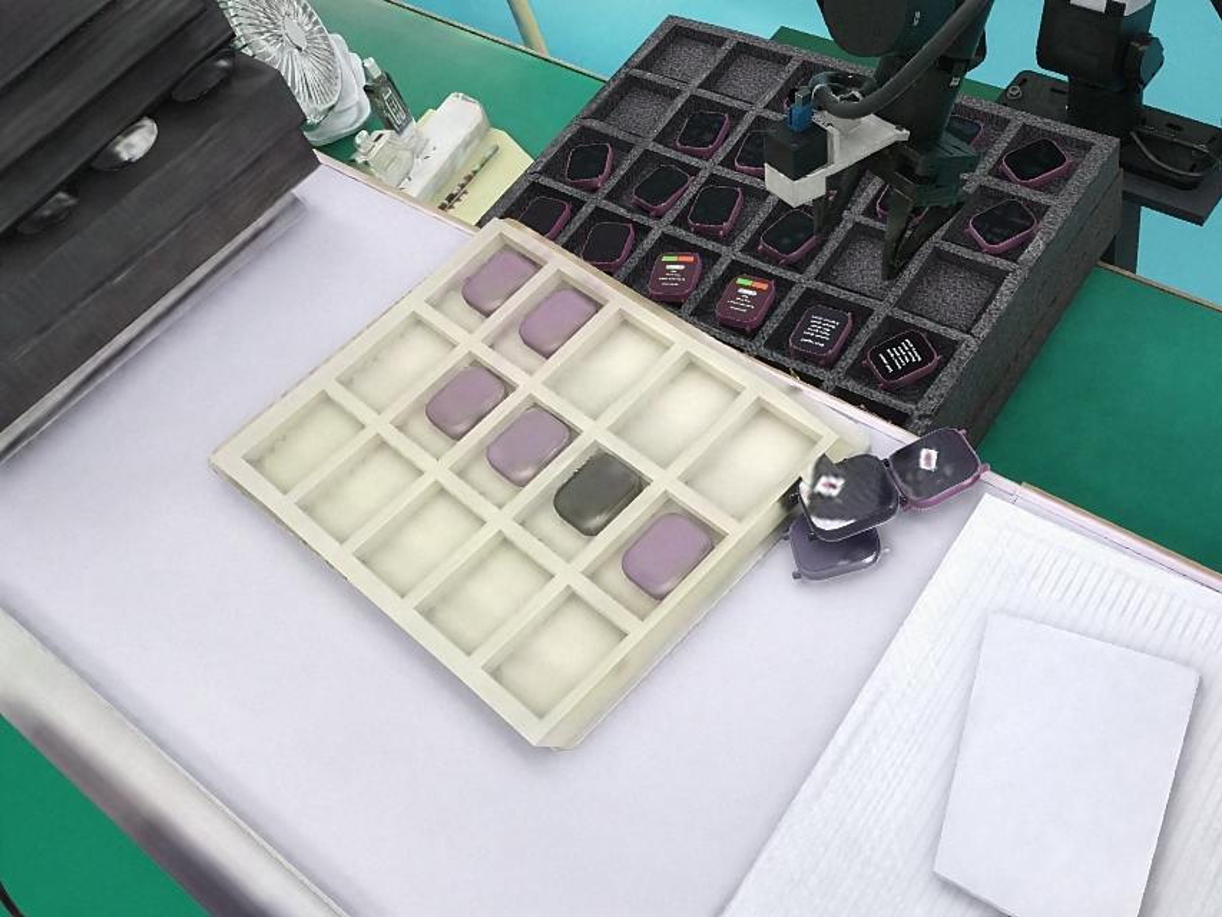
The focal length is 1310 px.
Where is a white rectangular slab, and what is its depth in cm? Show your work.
Position in the image: (1063, 783)
Edges: (958, 751), (1167, 805)
Span in pixels = √((1167 - 958)² + (805 - 751)²) = 216 px
Physical span ≈ 9.2 cm
Depth = focal length × physical span / span in pixels = 1310 × 9.2 / 216 = 55.8 cm
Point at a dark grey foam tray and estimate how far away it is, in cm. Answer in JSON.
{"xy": [1109, 198], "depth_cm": 103.3}
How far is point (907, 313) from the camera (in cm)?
95.3
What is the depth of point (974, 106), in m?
1.05
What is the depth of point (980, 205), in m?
1.01
